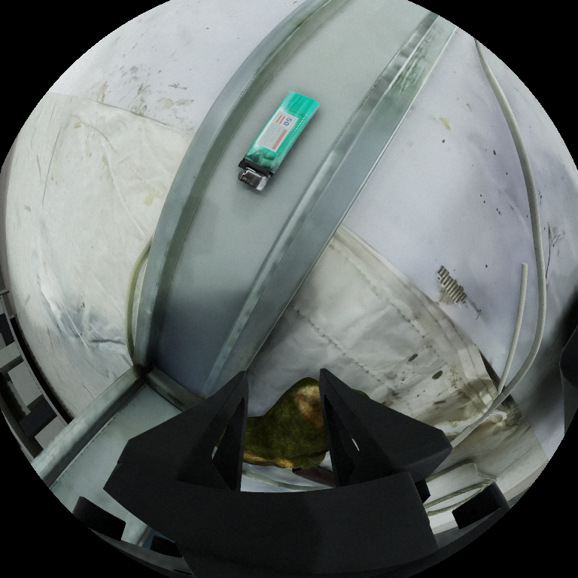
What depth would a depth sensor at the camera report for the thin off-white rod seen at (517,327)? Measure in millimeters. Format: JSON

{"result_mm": 127}

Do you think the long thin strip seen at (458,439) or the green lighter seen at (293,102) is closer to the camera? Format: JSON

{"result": "green lighter"}

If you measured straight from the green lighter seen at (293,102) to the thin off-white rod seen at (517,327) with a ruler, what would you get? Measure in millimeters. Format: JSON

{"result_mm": 284}

